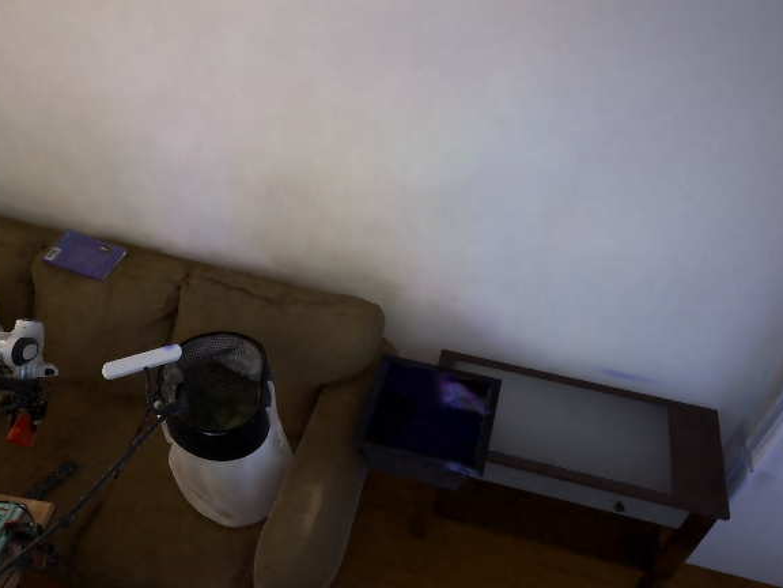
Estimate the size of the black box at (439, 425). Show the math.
True size ≈ 37.4 cm
Endpoints: (361, 409), (490, 437)
Size in pixels = √((490 − 361)² + (437 − 409)²) = 132 px
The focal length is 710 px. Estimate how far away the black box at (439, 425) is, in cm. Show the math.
Depth = focal length × true size / size in pixels = 710 × 37.4 / 132 = 201.2 cm
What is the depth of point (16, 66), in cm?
218.1
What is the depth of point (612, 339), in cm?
229.1
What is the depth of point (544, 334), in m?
2.352
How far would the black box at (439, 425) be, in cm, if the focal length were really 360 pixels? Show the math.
Depth = focal length × true size / size in pixels = 360 × 37.4 / 132 = 102.0 cm
